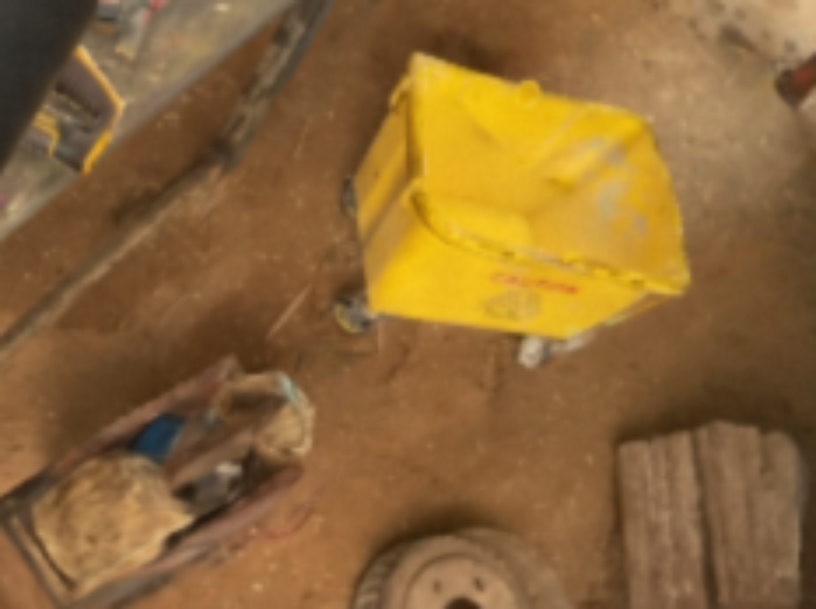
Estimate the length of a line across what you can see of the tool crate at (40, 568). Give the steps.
True size ~ 22.0 cm
Edge pixels: (118, 420), (195, 553)
Apparent size = sqrt((195 - 118)**2 + (553 - 420)**2) = 154 px
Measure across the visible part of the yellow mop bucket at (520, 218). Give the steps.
True size ~ 59.7 cm
Edge pixels: (344, 183), (685, 252)
Apparent size = sqrt((685 - 344)**2 + (252 - 183)**2) = 348 px
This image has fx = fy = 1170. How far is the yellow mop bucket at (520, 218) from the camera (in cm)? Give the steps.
Distance = focal length * true size / apparent size = 1170 * 59.7 / 348 = 200.7 cm
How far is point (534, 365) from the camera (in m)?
2.13
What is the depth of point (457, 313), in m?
1.95
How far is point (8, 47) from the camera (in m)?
0.51
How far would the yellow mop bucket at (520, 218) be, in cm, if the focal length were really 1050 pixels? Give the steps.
Distance = focal length * true size / apparent size = 1050 * 59.7 / 348 = 180.1 cm
